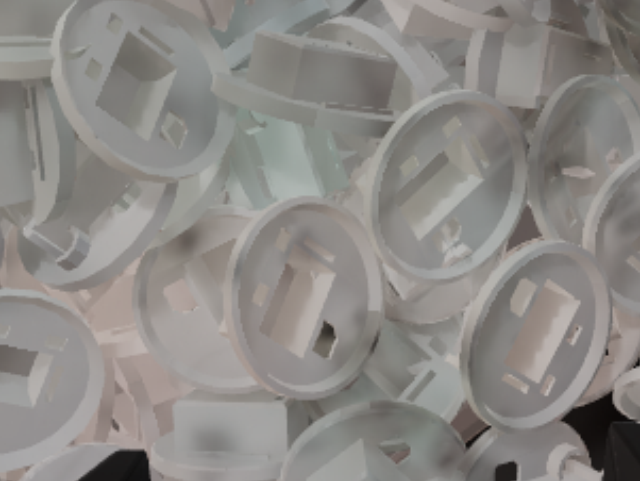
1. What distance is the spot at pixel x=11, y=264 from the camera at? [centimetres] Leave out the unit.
21.3
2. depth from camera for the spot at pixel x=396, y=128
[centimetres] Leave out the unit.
18.9
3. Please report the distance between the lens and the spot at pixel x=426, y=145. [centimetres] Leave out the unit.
19.5
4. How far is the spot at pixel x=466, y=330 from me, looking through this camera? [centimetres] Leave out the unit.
18.8
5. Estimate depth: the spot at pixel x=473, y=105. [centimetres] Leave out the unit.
19.7
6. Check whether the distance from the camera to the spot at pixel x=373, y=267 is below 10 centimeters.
No
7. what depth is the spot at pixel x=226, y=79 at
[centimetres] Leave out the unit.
19.5
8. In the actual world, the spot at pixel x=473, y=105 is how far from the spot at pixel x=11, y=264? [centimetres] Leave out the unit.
8.5
